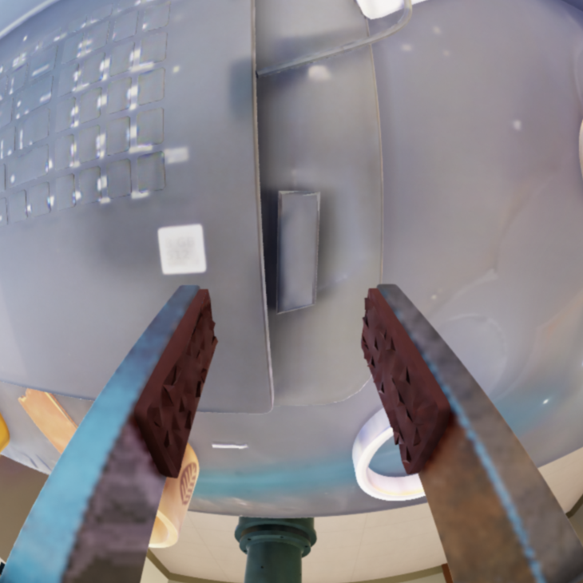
what is distance between the rectangular block at [295, 294] and the white tape roll at [372, 438] Around 104 mm, point to point.
What is the distance between the spot at pixel [72, 430] and the spot at pixel [54, 353], measured point to point? Roughly 115 mm.
How much is the distance from the spot at pixel [7, 321] to the spot at pixel [282, 35]? Close to 215 mm.
